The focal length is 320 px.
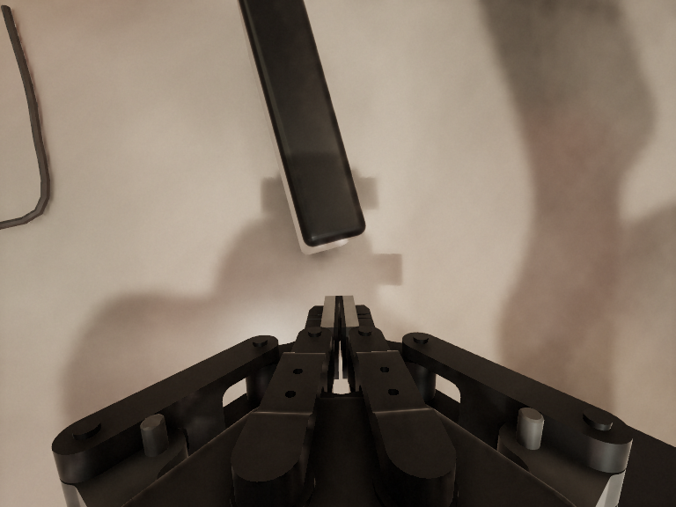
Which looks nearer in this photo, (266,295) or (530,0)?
(266,295)

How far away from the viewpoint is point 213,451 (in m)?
0.066

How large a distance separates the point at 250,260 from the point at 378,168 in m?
0.139

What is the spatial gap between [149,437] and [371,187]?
248mm

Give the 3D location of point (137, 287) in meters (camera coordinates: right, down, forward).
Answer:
(-0.160, 0.027, 0.256)

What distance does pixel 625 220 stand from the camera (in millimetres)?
320

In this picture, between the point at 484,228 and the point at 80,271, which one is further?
the point at 484,228

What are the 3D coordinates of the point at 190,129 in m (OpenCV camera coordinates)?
(-0.124, -0.104, 0.269)

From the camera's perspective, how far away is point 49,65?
10.11 inches

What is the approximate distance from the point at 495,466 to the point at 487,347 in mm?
258

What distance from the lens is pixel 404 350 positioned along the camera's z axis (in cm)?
10.5

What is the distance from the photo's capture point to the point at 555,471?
0.067 metres

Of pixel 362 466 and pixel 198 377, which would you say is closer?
pixel 362 466

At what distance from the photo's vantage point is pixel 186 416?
8.2 centimetres

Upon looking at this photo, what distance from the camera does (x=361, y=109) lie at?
29.0 centimetres

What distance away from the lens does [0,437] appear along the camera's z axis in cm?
23.7

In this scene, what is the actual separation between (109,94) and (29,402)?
0.248 meters
